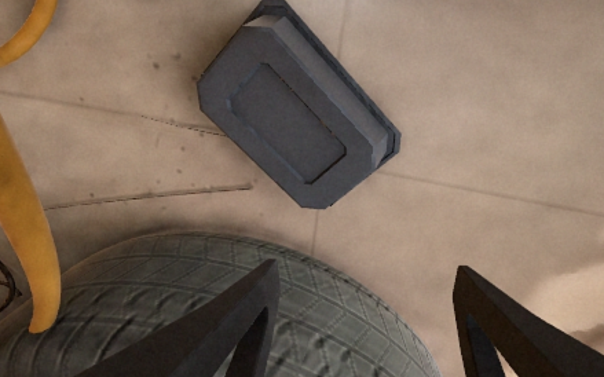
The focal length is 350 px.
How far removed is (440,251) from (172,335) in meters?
0.368

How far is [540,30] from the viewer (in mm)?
270

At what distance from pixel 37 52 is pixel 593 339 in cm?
71.1

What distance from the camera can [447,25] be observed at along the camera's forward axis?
287 mm

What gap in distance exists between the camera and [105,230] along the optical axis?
0.493m

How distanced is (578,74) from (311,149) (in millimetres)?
244

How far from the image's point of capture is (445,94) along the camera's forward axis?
0.311 m

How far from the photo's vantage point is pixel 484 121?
1.022 ft

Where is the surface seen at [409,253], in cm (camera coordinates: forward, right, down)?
(39.5, 12.9, 7.7)

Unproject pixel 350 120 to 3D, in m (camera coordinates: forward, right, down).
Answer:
(0.289, 0.042, -0.057)

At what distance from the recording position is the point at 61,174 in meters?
0.468

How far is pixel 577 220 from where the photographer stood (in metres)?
0.328

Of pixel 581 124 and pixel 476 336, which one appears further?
pixel 581 124

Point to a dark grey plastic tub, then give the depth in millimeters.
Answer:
[317,98], 288 millimeters

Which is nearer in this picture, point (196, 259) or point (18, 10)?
point (196, 259)

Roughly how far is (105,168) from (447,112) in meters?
0.396

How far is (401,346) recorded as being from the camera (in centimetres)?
35.1

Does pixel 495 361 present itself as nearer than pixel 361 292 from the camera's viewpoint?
Yes
